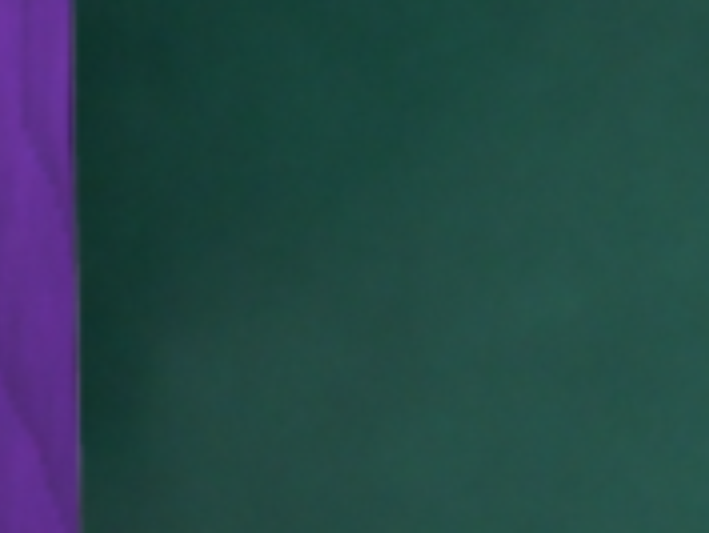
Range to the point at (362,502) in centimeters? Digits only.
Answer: 19.1
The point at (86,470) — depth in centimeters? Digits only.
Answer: 18.7
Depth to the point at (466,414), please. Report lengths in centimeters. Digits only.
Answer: 18.9
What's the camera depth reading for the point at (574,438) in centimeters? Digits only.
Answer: 19.1
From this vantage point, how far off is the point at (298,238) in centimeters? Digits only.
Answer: 18.0
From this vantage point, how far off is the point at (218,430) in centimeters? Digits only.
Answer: 18.7
